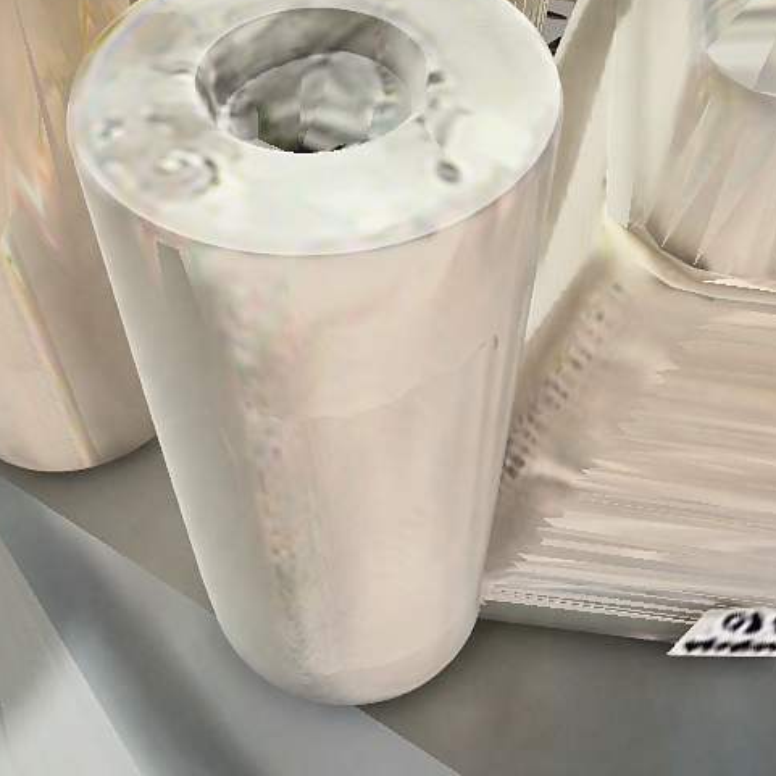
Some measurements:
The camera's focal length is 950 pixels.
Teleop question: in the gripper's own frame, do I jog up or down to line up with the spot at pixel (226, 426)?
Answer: Down.
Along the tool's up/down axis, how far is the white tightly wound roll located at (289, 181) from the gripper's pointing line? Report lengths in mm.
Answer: Up 25 mm.
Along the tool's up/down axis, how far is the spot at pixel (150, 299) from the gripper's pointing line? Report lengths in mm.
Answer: Up 1 mm.
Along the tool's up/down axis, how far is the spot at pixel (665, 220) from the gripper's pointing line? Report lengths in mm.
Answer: Up 3 mm.
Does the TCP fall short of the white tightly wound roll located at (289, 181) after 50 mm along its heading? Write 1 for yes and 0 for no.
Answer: 1
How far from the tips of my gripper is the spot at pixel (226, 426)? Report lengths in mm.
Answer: About 83 mm.
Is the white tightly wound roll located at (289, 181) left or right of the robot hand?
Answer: Left.
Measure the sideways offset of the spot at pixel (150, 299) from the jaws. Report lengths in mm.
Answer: Left 36 mm.
